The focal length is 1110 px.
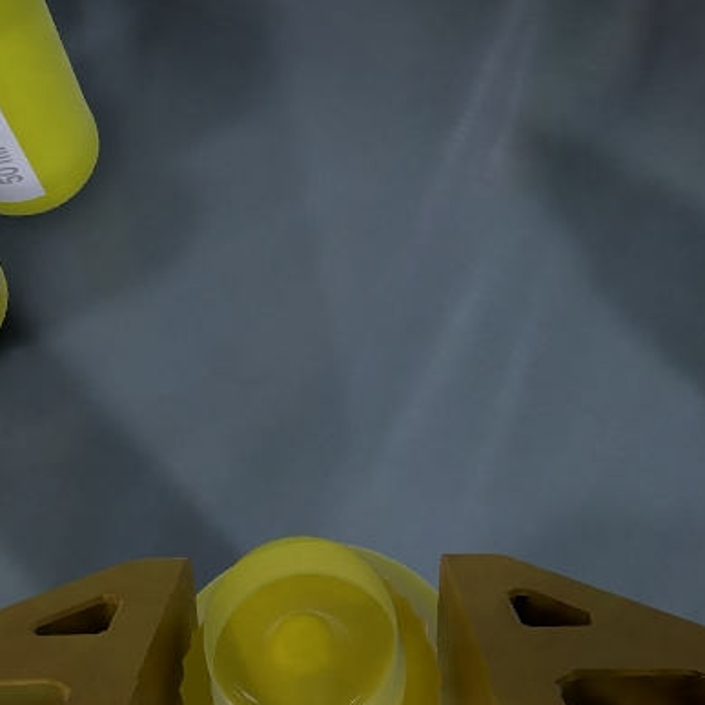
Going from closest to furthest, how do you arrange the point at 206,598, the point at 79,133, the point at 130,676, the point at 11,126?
the point at 130,676
the point at 206,598
the point at 11,126
the point at 79,133

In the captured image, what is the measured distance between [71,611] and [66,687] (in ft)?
0.04

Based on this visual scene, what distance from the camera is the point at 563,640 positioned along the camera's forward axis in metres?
0.08

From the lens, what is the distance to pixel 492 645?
7.6 centimetres

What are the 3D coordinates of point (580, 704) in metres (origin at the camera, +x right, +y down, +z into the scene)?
(0.015, 0.023, 0.074)

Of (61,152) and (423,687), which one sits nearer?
(423,687)

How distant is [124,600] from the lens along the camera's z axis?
0.274ft

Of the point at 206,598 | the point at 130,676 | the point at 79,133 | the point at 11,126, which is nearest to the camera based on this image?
the point at 130,676

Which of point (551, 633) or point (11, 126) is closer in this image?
point (551, 633)

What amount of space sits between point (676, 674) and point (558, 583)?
1.4cm

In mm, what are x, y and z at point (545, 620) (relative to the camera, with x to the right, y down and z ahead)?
(14, 20, 84)

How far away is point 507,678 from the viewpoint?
0.234 ft

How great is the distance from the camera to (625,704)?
0.07 m

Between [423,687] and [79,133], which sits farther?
[79,133]

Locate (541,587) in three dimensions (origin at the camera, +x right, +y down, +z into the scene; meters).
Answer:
(0.014, 0.018, 0.084)

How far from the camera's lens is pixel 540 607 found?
84 mm

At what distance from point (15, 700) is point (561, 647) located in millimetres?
36

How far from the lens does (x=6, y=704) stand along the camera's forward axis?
73 mm

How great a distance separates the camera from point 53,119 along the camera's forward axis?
0.714 feet

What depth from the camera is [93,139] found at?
24.1 cm

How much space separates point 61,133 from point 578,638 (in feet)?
0.58
